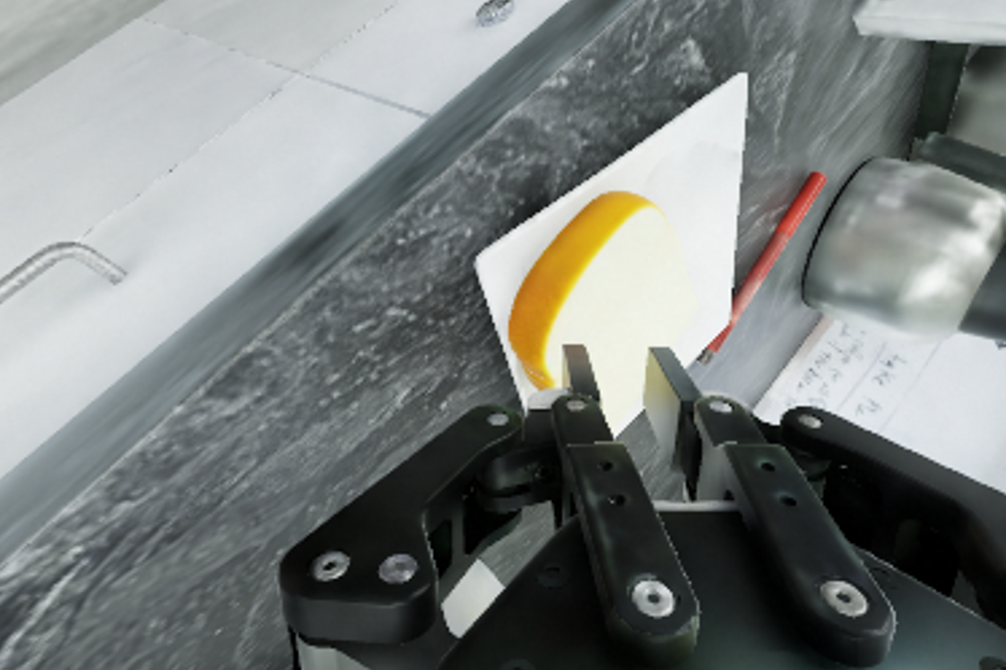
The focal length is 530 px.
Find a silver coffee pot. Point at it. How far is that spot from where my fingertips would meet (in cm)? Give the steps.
Where the fingertips would meet: at (616, 375), depth: about 17.1 cm
Silver coffee pot: at (948, 281), depth: about 42.8 cm
Forward = object depth - fingertip depth = 42.8 - 17.1 = 25.7 cm
Right of the fingertips: about 31.0 cm
Down from the fingertips: about -3.9 cm
Total distance = sqrt(forward^2 + right^2 + down^2) = sqrt(25.7^2 + 31.0^2 + (-3.9)^2) = 40.5 cm
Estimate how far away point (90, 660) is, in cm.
17.8
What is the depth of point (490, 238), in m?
0.222
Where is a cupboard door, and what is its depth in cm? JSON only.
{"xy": [133, 119], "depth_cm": 40.8}
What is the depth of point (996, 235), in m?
0.423
